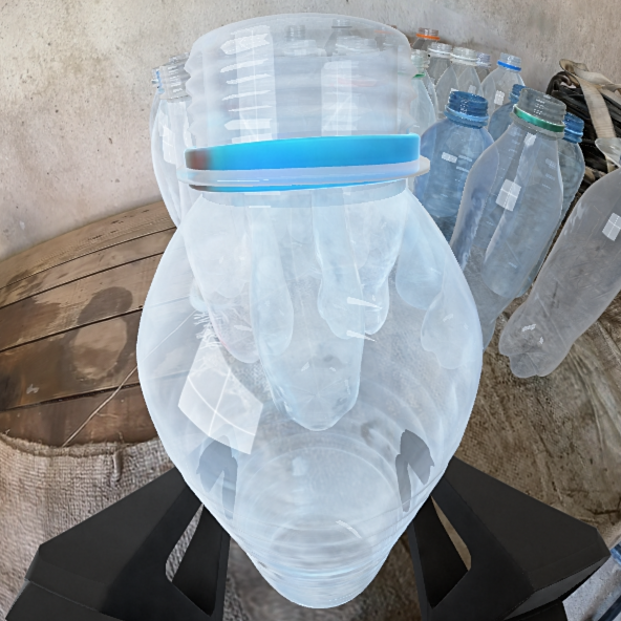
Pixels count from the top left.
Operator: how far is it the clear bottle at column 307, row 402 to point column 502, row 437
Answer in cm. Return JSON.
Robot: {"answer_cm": 27.1}
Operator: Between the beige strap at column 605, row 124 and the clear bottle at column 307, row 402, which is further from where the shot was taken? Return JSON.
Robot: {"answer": "beige strap"}
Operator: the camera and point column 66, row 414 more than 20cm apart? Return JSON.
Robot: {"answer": true}
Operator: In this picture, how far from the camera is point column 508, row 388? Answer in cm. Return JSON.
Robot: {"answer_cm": 25.5}
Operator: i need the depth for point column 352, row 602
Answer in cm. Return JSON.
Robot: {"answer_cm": 16.1}
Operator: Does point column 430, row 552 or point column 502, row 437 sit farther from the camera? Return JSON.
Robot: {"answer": "point column 502, row 437"}
